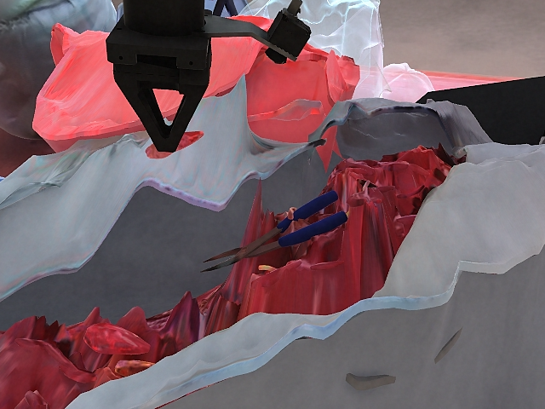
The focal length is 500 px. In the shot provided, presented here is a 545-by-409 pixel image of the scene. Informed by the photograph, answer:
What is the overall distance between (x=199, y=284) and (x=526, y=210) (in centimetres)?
36.4

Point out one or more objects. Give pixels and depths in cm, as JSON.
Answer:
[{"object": "blue handled metal snips", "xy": [329, 221], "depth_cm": 48.0}]

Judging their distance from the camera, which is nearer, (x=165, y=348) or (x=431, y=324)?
(x=431, y=324)

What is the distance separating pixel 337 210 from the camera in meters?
0.527

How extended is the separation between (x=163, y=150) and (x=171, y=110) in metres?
0.144

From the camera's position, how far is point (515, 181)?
1.357 ft

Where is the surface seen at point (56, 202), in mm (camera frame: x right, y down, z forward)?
(-229, -2, 530)

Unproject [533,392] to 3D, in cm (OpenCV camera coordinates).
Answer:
(20.6, 14.8, 39.5)

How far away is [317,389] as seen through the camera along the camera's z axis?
327 mm

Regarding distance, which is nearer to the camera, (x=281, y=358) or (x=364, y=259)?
(x=281, y=358)

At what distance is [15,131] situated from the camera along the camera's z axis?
1840mm

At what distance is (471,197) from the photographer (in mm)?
401

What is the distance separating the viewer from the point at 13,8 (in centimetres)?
151.4

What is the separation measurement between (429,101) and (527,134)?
0.636 metres

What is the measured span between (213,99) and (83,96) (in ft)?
0.652

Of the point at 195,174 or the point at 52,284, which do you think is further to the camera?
the point at 52,284

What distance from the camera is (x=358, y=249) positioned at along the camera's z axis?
18.17 inches

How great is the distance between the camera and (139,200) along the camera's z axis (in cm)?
61.2
